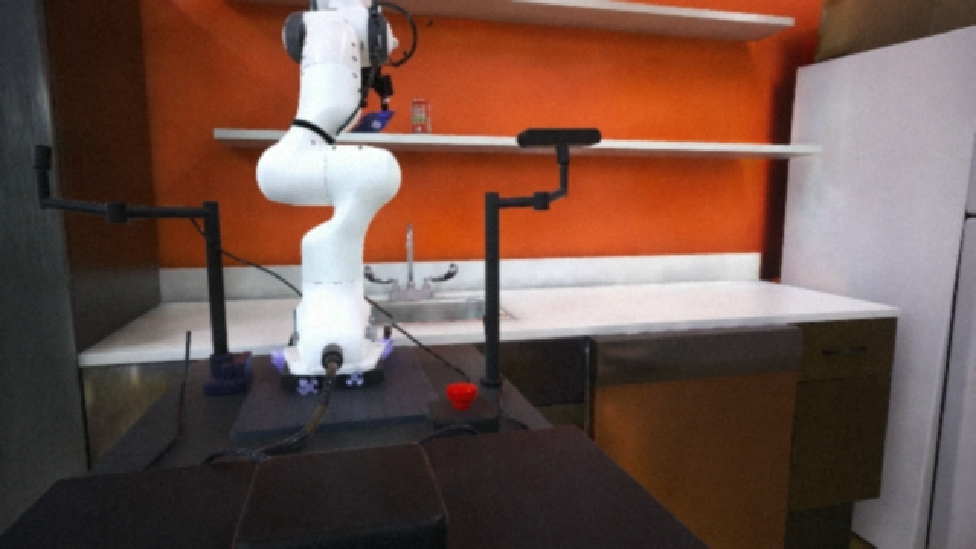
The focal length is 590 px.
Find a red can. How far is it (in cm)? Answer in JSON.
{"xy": [417, 112], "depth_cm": 177.3}
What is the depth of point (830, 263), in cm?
213.9
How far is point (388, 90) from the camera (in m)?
1.685
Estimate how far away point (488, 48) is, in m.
1.979
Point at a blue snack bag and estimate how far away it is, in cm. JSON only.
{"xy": [375, 125], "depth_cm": 174.2}
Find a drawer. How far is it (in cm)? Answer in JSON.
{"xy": [833, 353], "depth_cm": 168.9}
